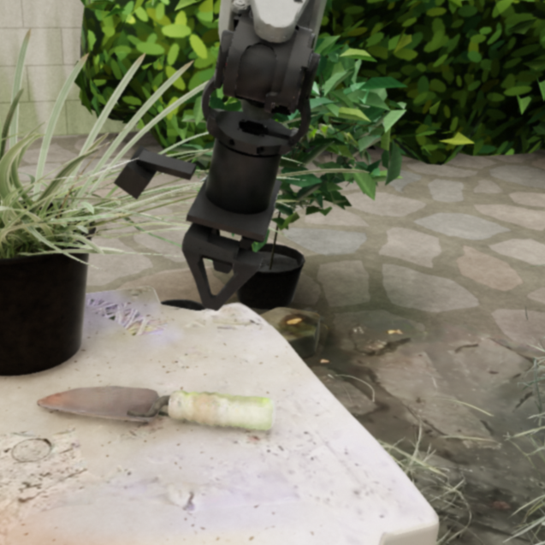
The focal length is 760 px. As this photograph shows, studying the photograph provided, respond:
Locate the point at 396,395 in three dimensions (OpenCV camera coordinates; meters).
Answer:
(0.347, 0.345, 2.129)

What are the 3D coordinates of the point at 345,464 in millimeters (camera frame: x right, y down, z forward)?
(73, 194, 767)

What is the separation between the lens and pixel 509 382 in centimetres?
222.4

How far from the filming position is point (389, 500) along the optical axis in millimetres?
721

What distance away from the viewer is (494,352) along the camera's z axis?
7.812 feet

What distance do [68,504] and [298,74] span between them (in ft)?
1.428

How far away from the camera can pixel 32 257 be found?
800 mm

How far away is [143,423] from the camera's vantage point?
2.660 feet

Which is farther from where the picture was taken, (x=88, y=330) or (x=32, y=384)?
(x=88, y=330)

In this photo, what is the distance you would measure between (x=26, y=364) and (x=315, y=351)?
1.521 metres

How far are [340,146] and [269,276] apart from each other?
0.594m

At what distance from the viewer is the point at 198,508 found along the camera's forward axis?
696mm

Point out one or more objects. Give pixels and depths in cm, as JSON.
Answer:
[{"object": "garden trowel", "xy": [251, 412], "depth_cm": 79.0}, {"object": "striped leaf", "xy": [179, 72], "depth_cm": 99.4}]

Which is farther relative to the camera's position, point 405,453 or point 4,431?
point 405,453

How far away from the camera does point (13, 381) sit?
34.26 inches

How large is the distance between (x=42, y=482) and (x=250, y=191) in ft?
1.141

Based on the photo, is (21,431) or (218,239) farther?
(21,431)

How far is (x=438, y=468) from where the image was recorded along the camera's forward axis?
6.059 feet
